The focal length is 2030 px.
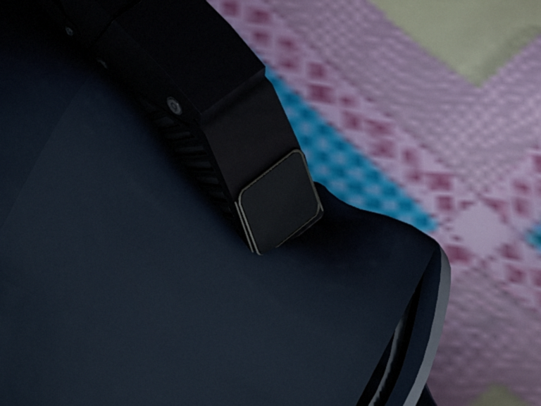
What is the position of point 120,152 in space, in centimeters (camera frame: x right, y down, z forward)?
(-4.0, -1.3, 53.5)

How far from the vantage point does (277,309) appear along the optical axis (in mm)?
541

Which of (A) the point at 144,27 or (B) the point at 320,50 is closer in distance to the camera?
(A) the point at 144,27

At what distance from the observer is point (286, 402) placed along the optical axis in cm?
54.1

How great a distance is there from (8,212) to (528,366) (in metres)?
0.265

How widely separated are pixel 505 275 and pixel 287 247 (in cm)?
21.8

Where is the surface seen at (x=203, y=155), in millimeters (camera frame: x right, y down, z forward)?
(-18, -12, 533)

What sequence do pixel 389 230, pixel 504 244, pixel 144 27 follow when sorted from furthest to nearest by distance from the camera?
pixel 504 244
pixel 389 230
pixel 144 27

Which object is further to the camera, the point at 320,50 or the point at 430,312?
the point at 320,50

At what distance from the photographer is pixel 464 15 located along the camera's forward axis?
793 mm

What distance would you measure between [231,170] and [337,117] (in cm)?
23.8

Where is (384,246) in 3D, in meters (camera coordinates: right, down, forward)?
(0.032, 0.012, 0.562)

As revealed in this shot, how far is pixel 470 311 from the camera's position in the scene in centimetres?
74.2

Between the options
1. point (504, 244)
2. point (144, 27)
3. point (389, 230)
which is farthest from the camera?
point (504, 244)

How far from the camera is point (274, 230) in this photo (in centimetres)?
54.5

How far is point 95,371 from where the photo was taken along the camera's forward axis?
53.2 centimetres

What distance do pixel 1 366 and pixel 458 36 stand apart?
0.309 m

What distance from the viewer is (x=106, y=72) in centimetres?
54.3

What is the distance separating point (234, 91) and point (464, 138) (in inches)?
9.97

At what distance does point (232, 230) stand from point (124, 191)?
0.031m

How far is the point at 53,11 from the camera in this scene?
0.547 metres

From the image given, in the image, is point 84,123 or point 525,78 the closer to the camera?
point 84,123

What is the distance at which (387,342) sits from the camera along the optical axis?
552mm
